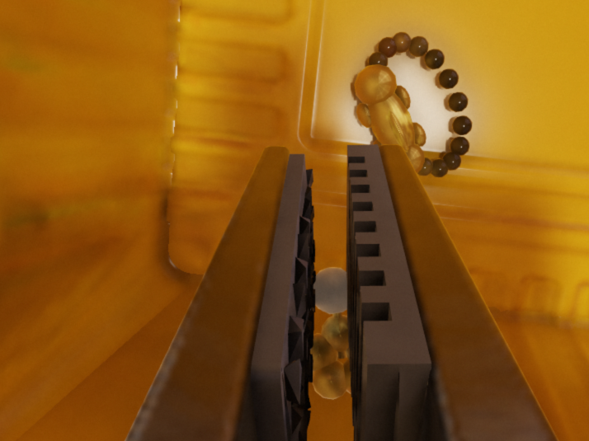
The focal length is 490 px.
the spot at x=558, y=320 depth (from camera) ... 5.4 inches
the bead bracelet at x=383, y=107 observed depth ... 4.8 inches
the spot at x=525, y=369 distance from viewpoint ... 4.8 inches
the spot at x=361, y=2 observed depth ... 5.0 inches
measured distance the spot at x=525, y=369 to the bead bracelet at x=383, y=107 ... 3.0 inches
